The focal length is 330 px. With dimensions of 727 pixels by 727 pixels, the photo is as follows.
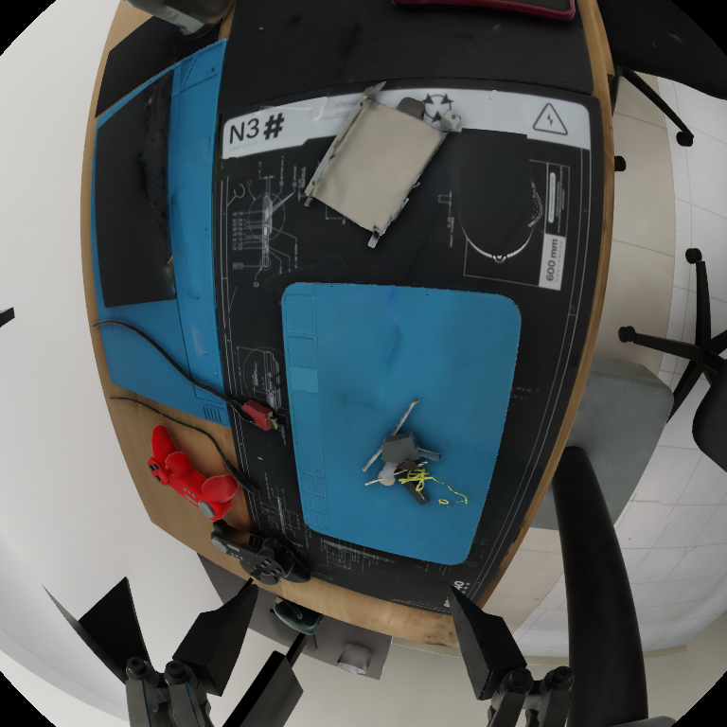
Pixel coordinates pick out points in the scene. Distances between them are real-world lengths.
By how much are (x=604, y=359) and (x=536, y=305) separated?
842mm

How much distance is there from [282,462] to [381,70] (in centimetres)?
39.8

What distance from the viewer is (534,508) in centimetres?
26.9

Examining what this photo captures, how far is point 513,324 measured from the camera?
0.729 feet

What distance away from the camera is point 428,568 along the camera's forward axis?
339 millimetres

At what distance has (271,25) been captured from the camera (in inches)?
7.47

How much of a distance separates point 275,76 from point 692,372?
4.290ft

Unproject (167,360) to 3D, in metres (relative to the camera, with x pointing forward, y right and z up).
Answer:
(0.371, -0.253, 0.004)

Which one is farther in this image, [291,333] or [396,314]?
[291,333]

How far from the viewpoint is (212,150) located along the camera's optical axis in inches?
10.07

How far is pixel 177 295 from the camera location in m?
0.33

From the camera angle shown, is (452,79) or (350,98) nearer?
(452,79)

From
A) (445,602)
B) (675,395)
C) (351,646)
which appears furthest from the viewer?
(675,395)

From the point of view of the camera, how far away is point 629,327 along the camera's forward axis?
802 millimetres

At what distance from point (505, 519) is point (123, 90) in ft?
2.43

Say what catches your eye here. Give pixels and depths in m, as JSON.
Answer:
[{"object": "black printed work mat", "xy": [451, 252], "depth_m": 0.224}, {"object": "metal bracket", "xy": [393, 149], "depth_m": 0.208}, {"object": "blue silicone mat", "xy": [190, 165], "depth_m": 0.271}]

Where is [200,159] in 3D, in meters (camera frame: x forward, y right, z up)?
(0.265, -0.169, 0.211)

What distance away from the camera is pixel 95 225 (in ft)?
1.17
